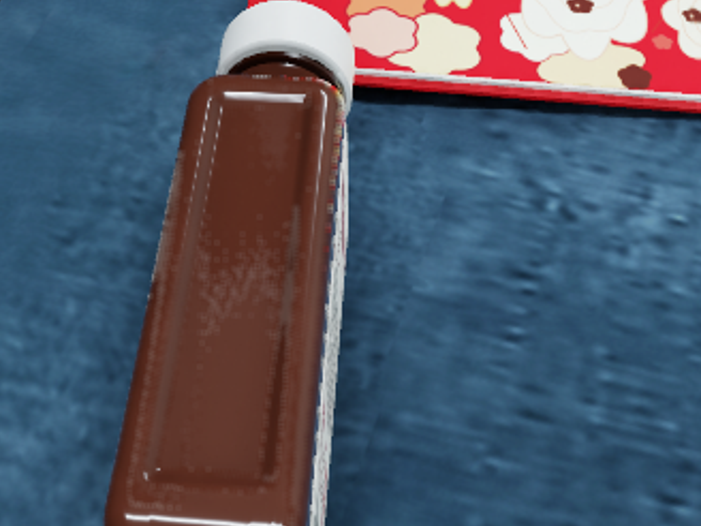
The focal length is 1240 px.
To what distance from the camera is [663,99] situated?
36.2 centimetres

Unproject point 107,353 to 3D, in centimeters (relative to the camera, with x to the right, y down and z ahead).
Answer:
(-6.2, 2.3, 31.7)

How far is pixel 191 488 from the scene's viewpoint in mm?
225

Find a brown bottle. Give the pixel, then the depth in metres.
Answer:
(214,432), 0.235 metres

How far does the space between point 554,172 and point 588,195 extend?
12 mm

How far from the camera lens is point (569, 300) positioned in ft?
1.07

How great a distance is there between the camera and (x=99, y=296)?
12.92 inches

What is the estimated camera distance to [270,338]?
248 millimetres

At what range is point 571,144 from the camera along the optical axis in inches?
14.18

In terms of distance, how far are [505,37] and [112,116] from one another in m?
0.12

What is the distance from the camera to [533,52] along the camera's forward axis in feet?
1.21

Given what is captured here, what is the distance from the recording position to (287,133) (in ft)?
0.92

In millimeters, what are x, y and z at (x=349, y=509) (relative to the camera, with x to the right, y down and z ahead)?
(0, 57, 290)
